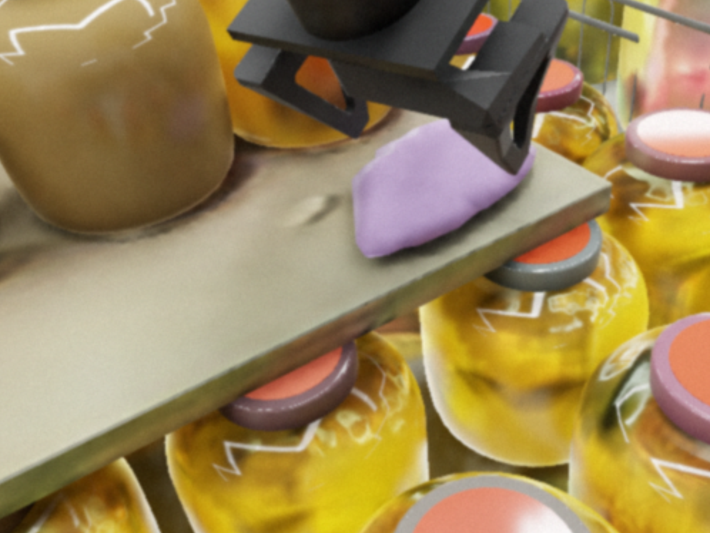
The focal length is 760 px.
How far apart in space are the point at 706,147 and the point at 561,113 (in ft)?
0.373

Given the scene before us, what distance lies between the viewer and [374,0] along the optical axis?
26.8 cm

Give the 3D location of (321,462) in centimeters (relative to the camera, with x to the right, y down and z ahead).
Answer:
(-1.4, 8.2, 31.8)

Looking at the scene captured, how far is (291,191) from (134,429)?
168 millimetres

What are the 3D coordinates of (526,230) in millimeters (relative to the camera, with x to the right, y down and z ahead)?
(85, -18, 372)

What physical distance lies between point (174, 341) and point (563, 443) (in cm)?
21.5

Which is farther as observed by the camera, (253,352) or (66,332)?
(66,332)

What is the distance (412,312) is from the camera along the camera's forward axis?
55.7 centimetres

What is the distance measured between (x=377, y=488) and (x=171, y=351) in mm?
106

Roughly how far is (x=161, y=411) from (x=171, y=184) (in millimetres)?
130

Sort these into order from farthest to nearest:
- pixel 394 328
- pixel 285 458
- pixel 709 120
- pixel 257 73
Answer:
pixel 394 328, pixel 709 120, pixel 257 73, pixel 285 458

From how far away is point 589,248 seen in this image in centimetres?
37.8

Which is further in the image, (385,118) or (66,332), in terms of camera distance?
(385,118)

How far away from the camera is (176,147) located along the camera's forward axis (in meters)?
0.377

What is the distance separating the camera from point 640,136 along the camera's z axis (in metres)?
0.461

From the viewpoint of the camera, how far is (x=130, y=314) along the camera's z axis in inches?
13.72

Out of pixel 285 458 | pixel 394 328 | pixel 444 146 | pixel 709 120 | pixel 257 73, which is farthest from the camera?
pixel 394 328

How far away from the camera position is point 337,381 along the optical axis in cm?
32.6

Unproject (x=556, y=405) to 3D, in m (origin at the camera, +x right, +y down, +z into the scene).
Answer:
(0.104, 0.071, 0.385)

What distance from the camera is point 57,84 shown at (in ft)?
1.115

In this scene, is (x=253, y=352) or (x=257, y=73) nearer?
(x=253, y=352)

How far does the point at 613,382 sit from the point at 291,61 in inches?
8.05

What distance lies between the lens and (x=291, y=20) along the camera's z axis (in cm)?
30.1
